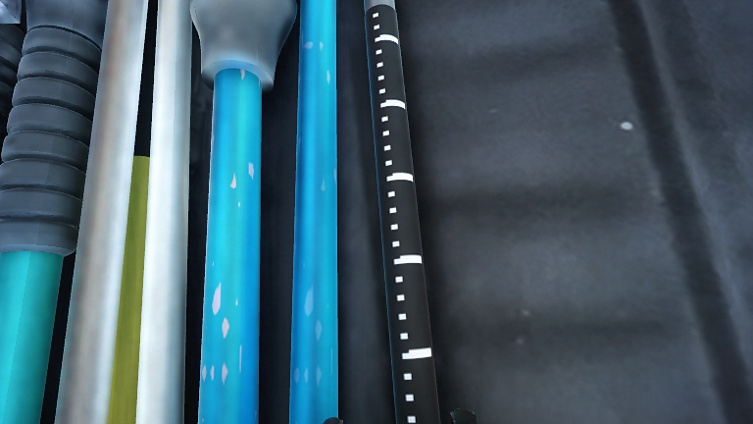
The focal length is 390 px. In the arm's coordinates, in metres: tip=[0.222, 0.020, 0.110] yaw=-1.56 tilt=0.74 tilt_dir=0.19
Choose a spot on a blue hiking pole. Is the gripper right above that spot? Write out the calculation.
Blue hiking pole: at (233, 265)
Spot straight below the gripper: (408, 413)
Gap right in the picture ≈ -0.050 m
Gap up in the picture ≈ 0.045 m
Picture right, in the arm's axes = (cos(yaw), sin(yaw)) = (cos(-1.56), sin(-1.56)) = (0.011, -1.000)
Picture up, in the arm's axes = (-sin(yaw), cos(yaw)) = (1.000, 0.011)
Move = gap right × picture right + gap up × picture up = -0.050 × (0.011, -1.000) + 0.045 × (1.000, 0.011) = (0.044, 0.050) m
Target = tip + move = (0.222, 0.020) + (0.044, 0.050) = (0.266, 0.070) m
Distance to move = √(0.044² + 0.050²) = 0.067 m
Lined up (within 0.02 m)? 0.067 ≥ 0.02, so no
